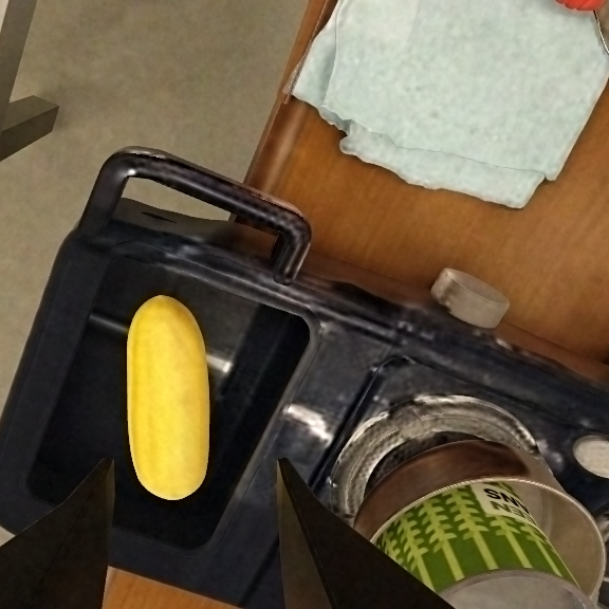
**Question:** What would you say the width of the yellow corn cob is in millimetres? Just the number.
**Answer:** 33

**Question:** Range to the yellow corn cob in millimetres? Just the number.
**Answer:** 249

